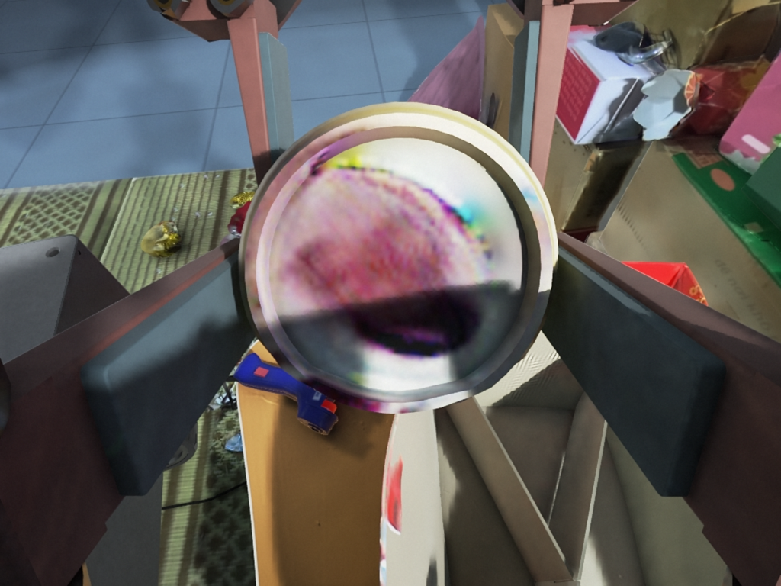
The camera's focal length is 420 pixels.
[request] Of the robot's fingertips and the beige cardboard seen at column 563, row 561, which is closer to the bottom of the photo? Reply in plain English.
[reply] The beige cardboard seen at column 563, row 561 is nearer the bottom of the photo than the robot's fingertips.
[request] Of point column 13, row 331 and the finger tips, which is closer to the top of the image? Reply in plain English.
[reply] The finger tips are nearer the top of the image than point column 13, row 331.
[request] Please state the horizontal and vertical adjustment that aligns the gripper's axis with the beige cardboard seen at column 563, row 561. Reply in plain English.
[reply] Approximately 10.2 centimeters right and 21.1 centimeters down.
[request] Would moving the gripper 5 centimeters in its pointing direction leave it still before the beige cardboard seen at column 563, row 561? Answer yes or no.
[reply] yes
